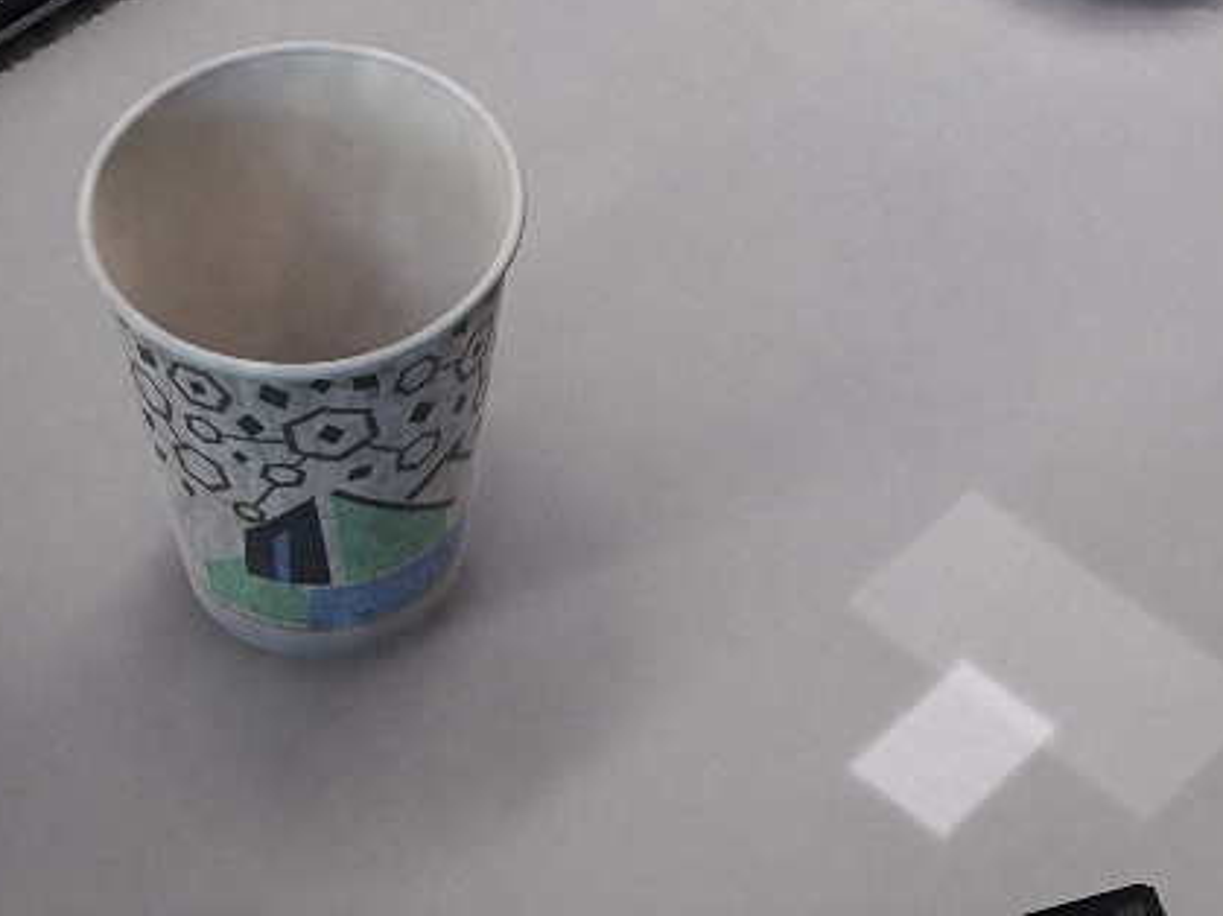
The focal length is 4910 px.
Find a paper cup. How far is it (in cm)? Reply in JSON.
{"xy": [354, 220], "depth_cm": 104.5}
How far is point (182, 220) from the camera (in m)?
1.024
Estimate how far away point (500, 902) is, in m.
1.012
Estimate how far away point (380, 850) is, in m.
1.018
